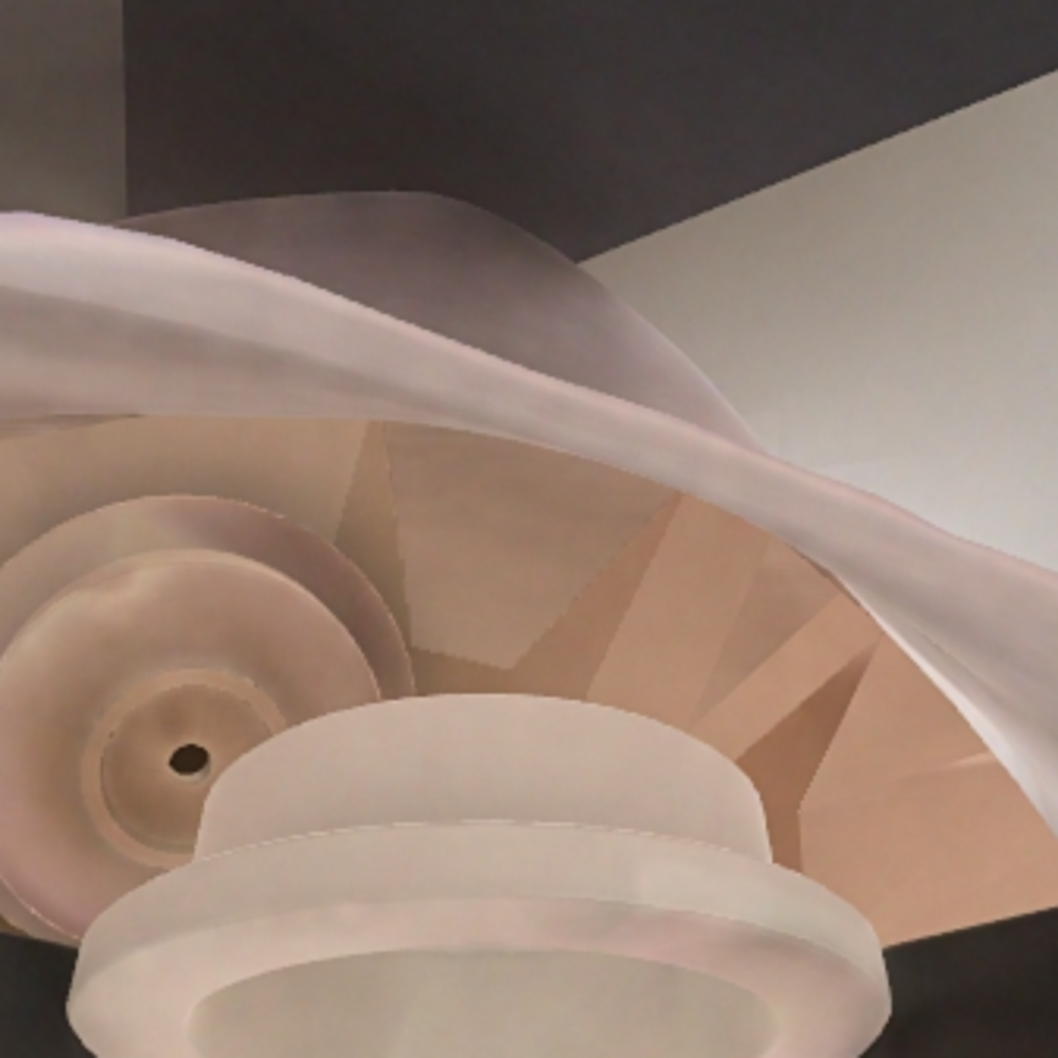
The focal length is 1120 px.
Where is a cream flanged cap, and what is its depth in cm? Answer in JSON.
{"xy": [441, 893], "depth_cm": 7.4}
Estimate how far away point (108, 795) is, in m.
0.15
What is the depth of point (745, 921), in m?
0.08
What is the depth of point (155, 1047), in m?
0.10
